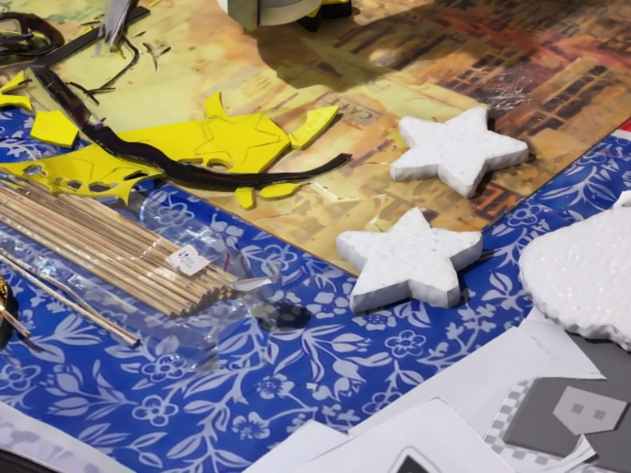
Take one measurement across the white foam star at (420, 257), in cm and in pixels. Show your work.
Physical size ~ 7.1 cm
Endpoints: (348, 261), (479, 255)
Apparent size = sqrt((479 - 348)**2 + (261 - 255)**2) = 131 px
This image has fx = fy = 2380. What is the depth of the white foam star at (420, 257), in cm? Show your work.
Depth = focal length * physical size / apparent size = 2380 * 7.1 / 131 = 129.0 cm
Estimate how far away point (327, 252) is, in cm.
130.7
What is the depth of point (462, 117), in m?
1.386
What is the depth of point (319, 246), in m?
1.312
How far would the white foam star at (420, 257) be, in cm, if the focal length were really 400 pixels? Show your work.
Depth = focal length * physical size / apparent size = 400 * 7.1 / 131 = 21.7 cm
